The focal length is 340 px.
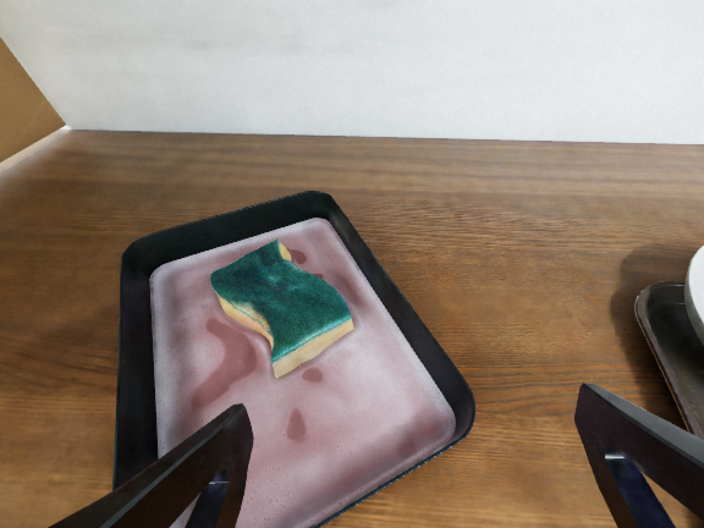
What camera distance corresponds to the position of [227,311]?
0.285 metres

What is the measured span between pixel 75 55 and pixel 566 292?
69.7 cm

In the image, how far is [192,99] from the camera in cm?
53.8

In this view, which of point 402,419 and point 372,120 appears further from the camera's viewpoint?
point 372,120

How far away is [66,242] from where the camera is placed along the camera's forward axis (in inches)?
15.60

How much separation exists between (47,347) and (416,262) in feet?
1.026

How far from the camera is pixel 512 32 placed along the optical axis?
15.81 inches

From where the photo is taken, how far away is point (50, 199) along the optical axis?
0.459m

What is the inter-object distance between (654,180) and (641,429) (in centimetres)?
49.4

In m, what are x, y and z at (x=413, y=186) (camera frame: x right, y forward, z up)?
(0.082, 0.424, 0.099)

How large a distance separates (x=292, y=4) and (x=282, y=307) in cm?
39.0

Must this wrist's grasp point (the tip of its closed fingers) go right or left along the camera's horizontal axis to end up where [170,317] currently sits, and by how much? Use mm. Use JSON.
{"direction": "left", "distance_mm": 162}

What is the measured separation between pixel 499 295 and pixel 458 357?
7.7 cm

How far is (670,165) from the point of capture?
415 mm

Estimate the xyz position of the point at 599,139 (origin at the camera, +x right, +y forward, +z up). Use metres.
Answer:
(0.379, 0.471, 0.189)

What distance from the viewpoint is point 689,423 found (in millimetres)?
186

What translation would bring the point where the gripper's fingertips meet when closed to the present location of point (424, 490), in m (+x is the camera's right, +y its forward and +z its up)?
(0.026, 0.103, -0.092)

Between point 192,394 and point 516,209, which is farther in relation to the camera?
point 516,209

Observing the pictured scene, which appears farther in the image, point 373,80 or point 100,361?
point 373,80

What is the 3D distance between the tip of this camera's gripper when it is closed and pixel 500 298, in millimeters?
227

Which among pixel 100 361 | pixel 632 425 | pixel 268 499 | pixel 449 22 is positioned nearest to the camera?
pixel 632 425

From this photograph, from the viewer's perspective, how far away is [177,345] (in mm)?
275

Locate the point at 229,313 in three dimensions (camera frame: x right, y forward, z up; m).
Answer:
(-0.096, 0.287, -0.040)

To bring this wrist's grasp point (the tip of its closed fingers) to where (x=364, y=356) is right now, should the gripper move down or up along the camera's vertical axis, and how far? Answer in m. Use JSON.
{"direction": "down", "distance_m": 0.026}

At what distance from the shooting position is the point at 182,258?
0.341 meters

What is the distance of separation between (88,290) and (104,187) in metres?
0.190

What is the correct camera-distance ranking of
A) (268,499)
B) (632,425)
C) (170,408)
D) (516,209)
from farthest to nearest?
1. (516,209)
2. (170,408)
3. (268,499)
4. (632,425)
